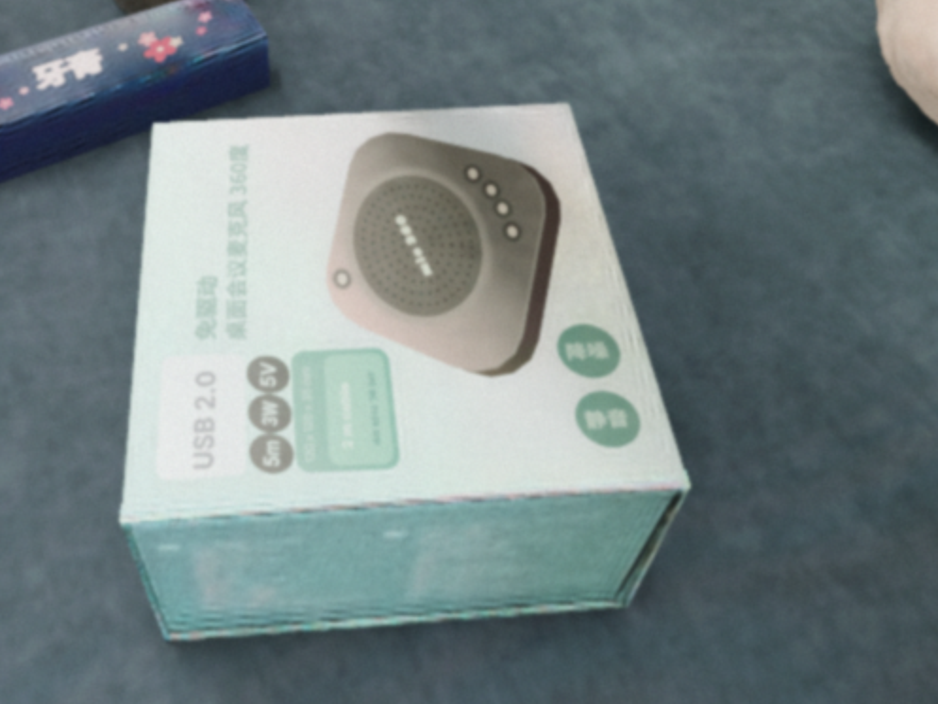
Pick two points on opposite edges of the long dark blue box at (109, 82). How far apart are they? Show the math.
Real size ≈ 6.1 cm
Endpoints: (91, 26), (128, 137)
Size in pixels = sqrt((128 - 91)^2 + (137 - 26)^2) = 117 px
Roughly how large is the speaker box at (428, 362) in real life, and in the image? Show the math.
Real size ≈ 16.0 cm
Endpoints: (132, 385), (645, 346)
Size in pixels = sqrt((645 - 132)^2 + (385 - 346)^2) = 514 px
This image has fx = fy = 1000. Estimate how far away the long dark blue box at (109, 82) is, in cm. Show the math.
Distance from the camera = focal length * real size / size in pixels = 1000 * 6.1 / 117 = 52.1 cm
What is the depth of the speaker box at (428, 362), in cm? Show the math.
Distance from the camera = focal length * real size / size in pixels = 1000 * 16.0 / 514 = 31.1 cm
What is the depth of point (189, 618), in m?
0.345
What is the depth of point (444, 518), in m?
0.296
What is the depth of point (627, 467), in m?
0.288
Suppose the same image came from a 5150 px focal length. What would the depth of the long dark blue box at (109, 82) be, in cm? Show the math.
Distance from the camera = focal length * real size / size in pixels = 5150 * 6.1 / 117 = 268.5 cm
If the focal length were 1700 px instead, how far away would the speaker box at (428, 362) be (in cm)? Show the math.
Distance from the camera = focal length * real size / size in pixels = 1700 * 16.0 / 514 = 52.9 cm
